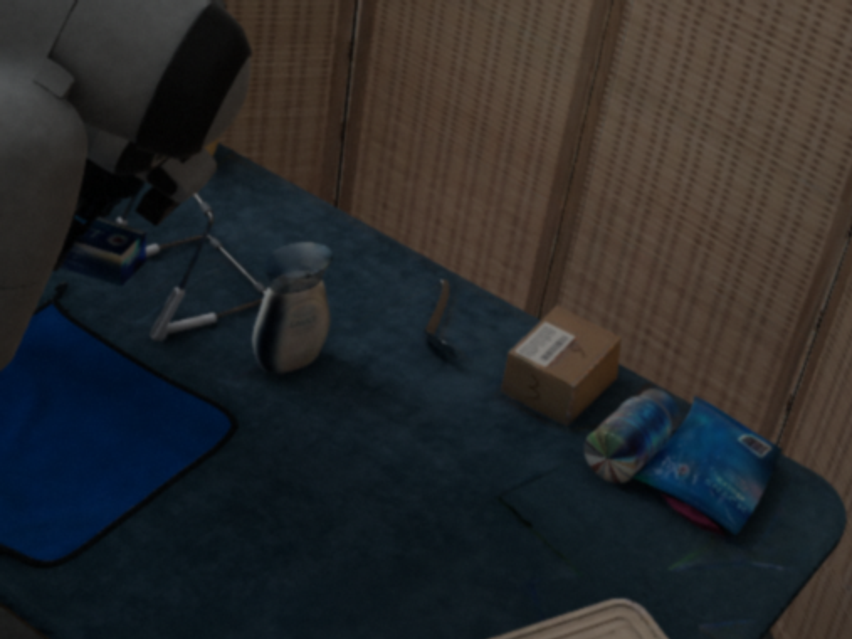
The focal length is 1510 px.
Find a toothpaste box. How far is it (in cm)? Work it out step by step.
Location: (88, 256)
Edges: (98, 278), (116, 222)
Size in the image = √((116 − 98)² + (278 − 222)²) = 59 px
Physical size ≈ 6.2 cm
Distance from the camera = focal length × physical size / size in the image = 1510 × 6.2 / 59 = 158.7 cm
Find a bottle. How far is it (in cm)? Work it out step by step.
Location: (288, 325)
Edges: (285, 371), (305, 242)
Size in the image = √((305 − 285)² + (371 − 242)²) = 131 px
Physical size ≈ 15.1 cm
Distance from the camera = focal length × physical size / size in the image = 1510 × 15.1 / 131 = 174.1 cm
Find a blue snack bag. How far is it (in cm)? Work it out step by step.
Location: (715, 464)
Edges: (667, 442), (759, 500)
Size in the image = √((759 − 667)² + (500 − 442)²) = 109 px
Physical size ≈ 11.6 cm
Distance from the camera = focal length × physical size / size in the image = 1510 × 11.6 / 109 = 160.7 cm
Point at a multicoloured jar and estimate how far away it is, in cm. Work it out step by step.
Location: (619, 463)
Edges: (595, 472), (661, 405)
Size in the image = √((661 − 595)² + (472 − 405)²) = 94 px
Physical size ≈ 10.3 cm
Distance from the camera = focal length × physical size / size in the image = 1510 × 10.3 / 94 = 165.5 cm
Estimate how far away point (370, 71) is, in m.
2.718
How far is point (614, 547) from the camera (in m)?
1.560
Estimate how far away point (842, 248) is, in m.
2.210
